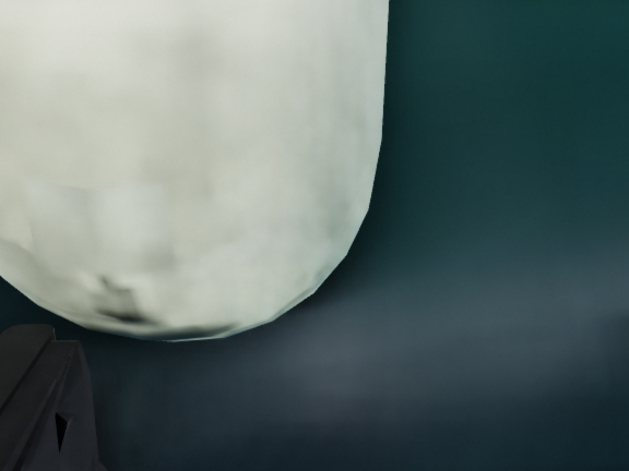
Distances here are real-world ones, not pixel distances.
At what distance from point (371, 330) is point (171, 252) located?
0.04 metres

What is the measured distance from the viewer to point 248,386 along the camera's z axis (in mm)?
83

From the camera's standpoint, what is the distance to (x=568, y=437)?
0.08 meters

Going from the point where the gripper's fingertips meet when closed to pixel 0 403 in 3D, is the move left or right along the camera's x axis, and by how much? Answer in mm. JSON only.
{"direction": "left", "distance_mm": 26}

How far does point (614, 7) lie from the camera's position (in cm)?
8.5

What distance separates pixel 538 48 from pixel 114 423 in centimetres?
5.2

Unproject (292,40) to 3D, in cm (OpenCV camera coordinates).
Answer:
(-0.1, -1.0, 4.8)

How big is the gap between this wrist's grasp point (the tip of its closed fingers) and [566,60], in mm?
37

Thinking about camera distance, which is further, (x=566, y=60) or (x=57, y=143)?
(x=566, y=60)

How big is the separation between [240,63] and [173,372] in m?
0.04

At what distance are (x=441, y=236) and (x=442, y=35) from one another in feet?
0.06

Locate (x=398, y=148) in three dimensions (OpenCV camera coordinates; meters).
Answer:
(0.008, -0.008, 0.085)

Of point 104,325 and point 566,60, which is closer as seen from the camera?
point 104,325

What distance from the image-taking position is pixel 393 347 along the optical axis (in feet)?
0.27

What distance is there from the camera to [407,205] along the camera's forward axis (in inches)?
3.31

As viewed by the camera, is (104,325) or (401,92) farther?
(401,92)

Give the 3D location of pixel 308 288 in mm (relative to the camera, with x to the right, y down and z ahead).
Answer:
(0, 4, 66)

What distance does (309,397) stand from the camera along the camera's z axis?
3.27 inches

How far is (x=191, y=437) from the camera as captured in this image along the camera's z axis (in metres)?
0.08

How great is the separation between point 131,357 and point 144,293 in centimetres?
3.0

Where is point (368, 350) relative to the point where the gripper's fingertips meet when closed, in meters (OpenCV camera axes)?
(-0.001, -0.003, 0.012)

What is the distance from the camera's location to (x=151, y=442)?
83 mm

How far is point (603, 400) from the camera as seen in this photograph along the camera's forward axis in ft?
0.27

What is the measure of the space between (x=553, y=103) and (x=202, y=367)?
0.132ft
